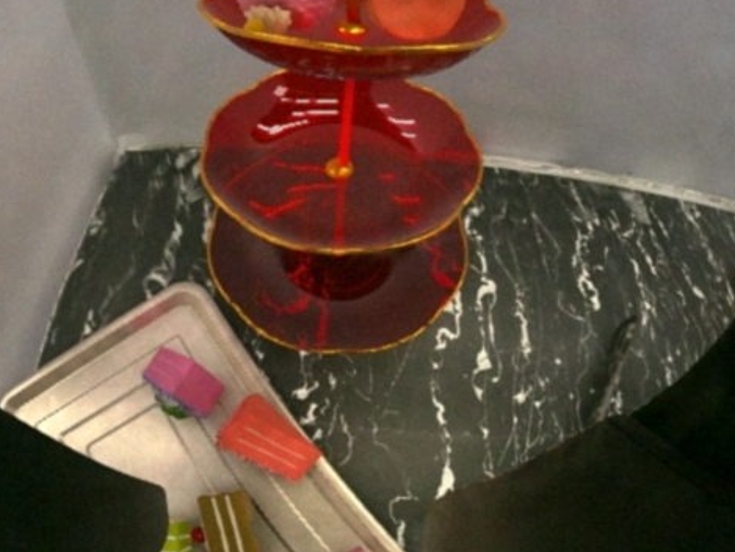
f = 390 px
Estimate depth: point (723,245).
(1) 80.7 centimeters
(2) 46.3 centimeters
2
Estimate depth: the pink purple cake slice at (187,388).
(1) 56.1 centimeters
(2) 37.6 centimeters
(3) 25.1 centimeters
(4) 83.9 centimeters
3
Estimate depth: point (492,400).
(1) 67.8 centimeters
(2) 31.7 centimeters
2
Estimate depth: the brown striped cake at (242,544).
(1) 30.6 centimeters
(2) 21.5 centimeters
2
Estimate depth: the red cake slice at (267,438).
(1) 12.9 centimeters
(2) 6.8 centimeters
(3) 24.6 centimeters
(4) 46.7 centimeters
3
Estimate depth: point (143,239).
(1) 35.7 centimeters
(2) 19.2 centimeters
1
